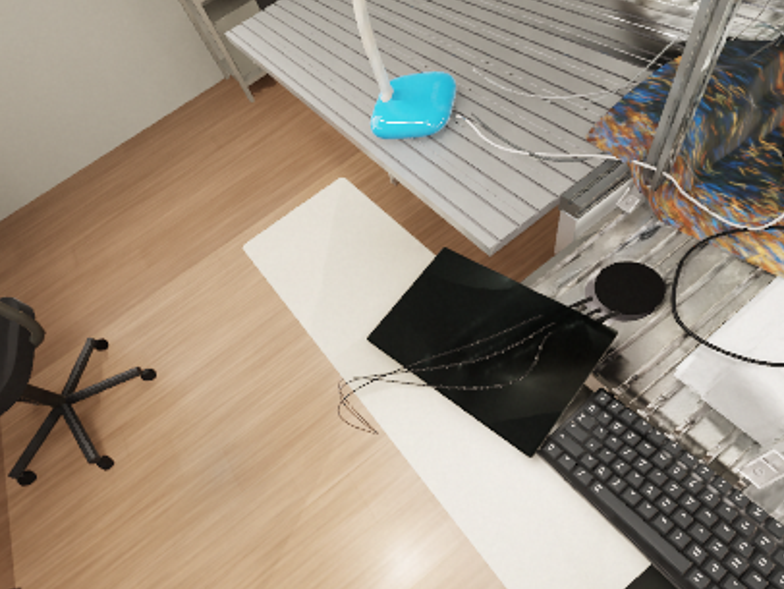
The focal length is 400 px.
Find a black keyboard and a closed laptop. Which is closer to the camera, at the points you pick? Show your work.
Black keyboard: pixel (615, 447), depth ≈ 50.1 cm
Closed laptop: pixel (427, 311), depth ≈ 65.5 cm
Compare the depths: 50.1 < 65.5
Answer: black keyboard
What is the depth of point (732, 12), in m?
0.436
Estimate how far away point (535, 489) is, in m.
0.519
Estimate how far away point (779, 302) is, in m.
0.539
